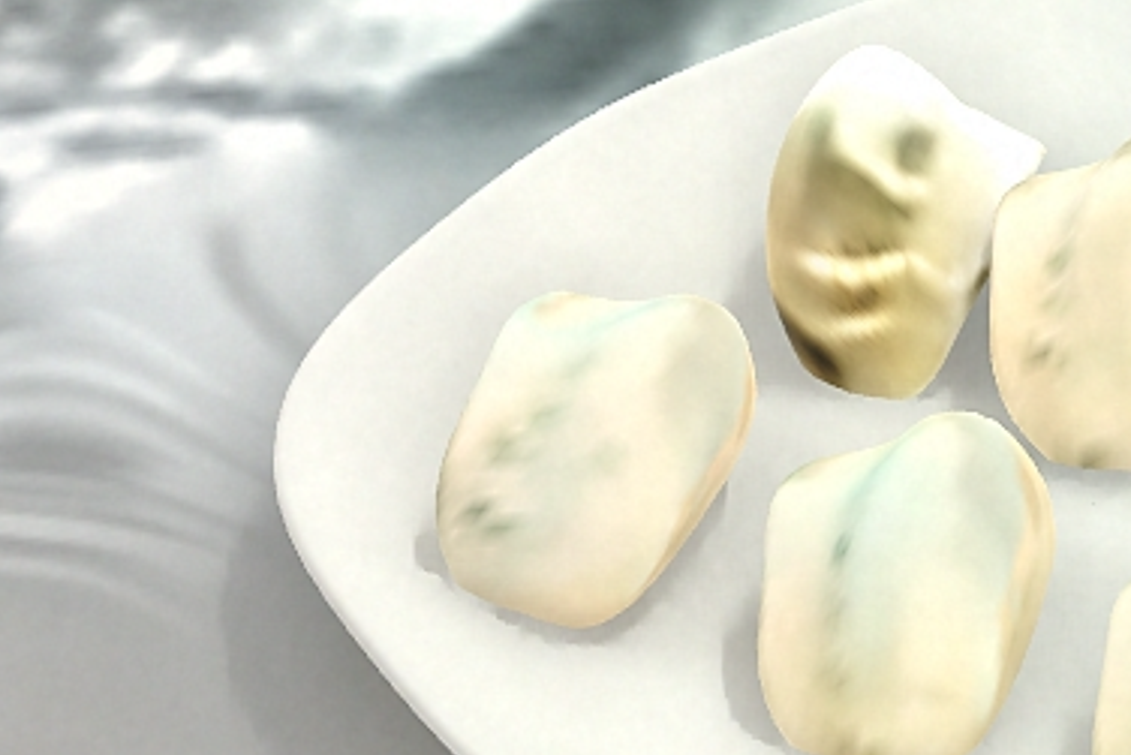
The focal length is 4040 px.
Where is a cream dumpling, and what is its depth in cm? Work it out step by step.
Location: (903, 648)
Opposite edges: (761, 578), (1043, 599)
Size in pixels = √((1043 − 761)² + (599 − 578)²) = 283 px
True size ≈ 3.4 cm
Distance = focal length × true size ÷ size in pixels = 4040 × 3.4 ÷ 283 = 48.5 cm
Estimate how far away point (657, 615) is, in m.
0.49
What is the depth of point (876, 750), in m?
0.47
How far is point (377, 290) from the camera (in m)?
0.52
